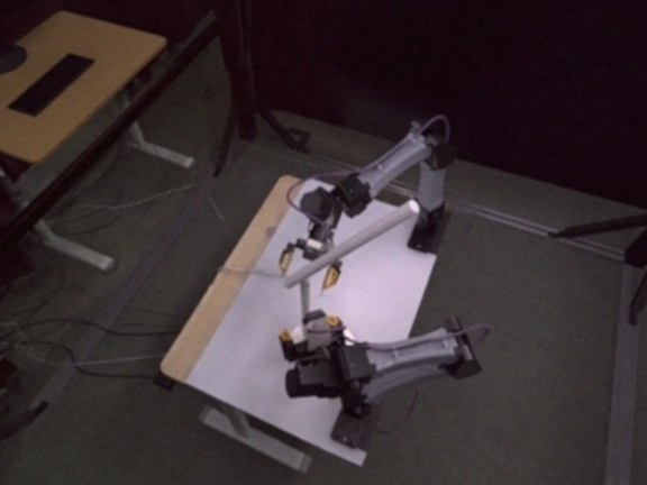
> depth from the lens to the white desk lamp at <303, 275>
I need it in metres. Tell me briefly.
I'd estimate 0.97 meters.
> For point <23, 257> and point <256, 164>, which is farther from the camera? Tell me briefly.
Looks like point <256, 164>.
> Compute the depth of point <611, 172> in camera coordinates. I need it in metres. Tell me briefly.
2.00 meters, roughly.
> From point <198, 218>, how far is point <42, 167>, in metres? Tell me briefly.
About 0.73 meters, straight-line.
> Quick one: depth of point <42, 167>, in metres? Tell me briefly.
The camera is 2.04 meters from point <42, 167>.
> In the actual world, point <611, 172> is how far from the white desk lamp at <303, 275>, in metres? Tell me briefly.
Around 1.64 meters, point to point.
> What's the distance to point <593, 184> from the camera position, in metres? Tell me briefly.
Approximately 2.08 meters.
